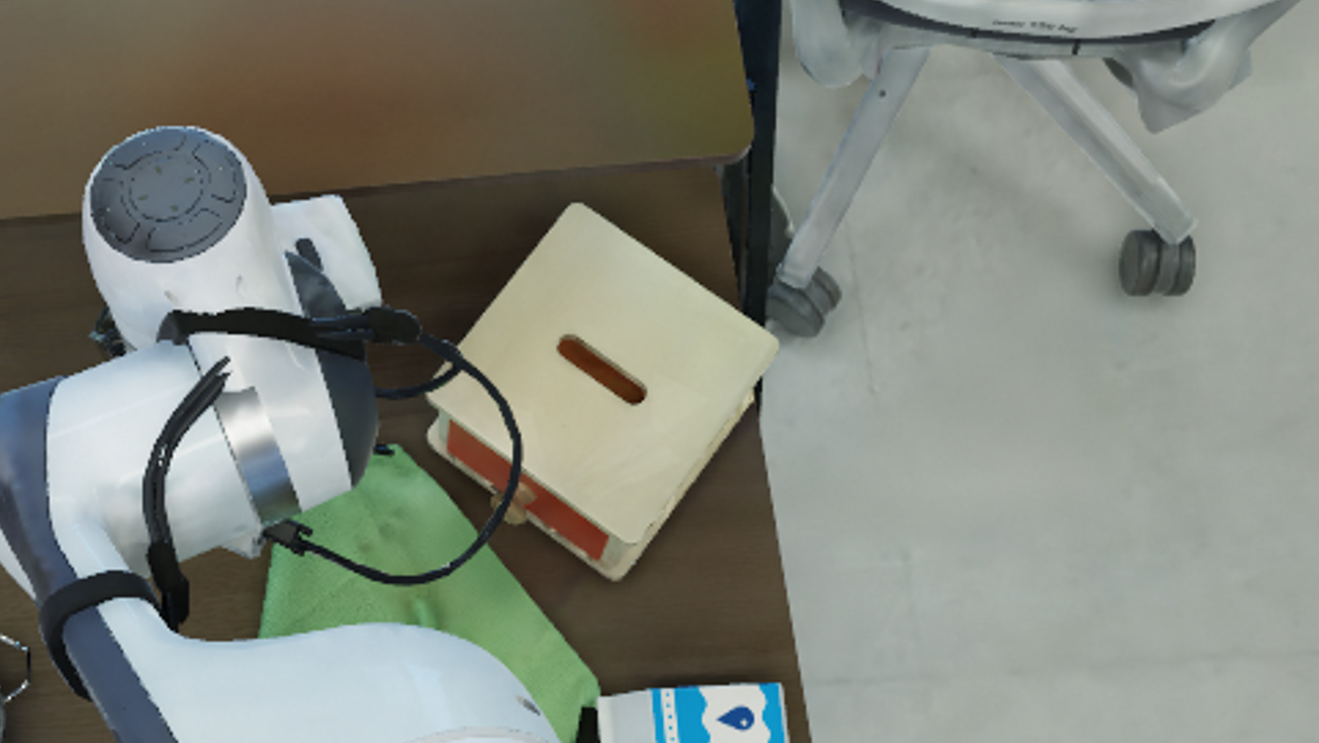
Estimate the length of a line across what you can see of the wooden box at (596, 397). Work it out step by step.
Real size ≈ 15.2 cm
Edges: (482, 314), (698, 471)
Apparent size = sqrt((698 - 482)^2 + (471 - 314)^2) = 267 px
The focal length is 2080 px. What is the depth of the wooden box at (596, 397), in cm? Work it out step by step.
Depth = focal length * real size / apparent size = 2080 * 15.2 / 267 = 118.4 cm
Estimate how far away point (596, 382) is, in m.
1.19
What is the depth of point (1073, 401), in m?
2.02
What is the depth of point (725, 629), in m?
1.25
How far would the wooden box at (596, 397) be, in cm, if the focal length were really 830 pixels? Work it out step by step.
Depth = focal length * real size / apparent size = 830 * 15.2 / 267 = 47.3 cm
